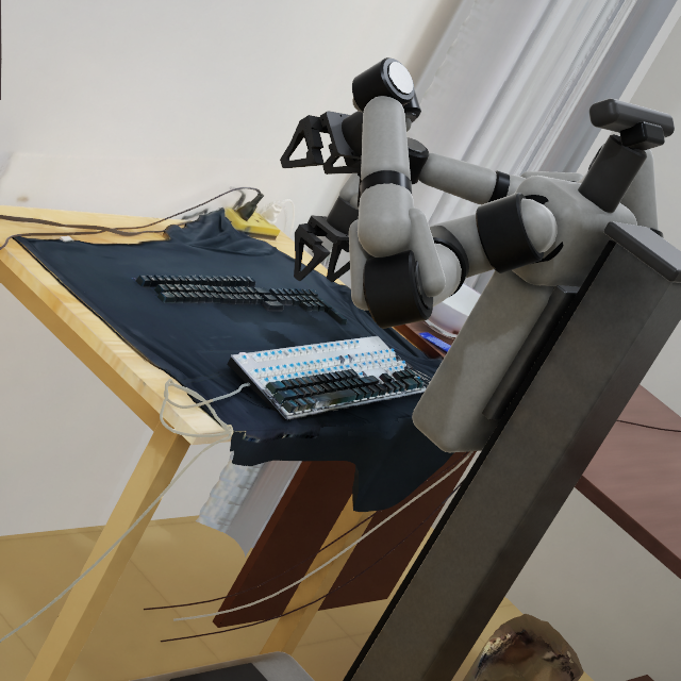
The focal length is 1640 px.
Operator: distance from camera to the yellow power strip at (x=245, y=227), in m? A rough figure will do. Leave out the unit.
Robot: 3.0
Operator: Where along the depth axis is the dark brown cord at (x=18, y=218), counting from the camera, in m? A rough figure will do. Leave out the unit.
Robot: 2.5
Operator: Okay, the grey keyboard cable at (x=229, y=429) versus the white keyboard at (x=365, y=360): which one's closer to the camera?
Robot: grey keyboard cable
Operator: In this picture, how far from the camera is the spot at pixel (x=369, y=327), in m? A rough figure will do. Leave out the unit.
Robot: 2.9
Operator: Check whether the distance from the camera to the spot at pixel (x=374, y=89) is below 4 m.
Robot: Yes.
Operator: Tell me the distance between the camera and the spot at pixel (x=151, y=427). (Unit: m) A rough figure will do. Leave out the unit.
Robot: 2.3
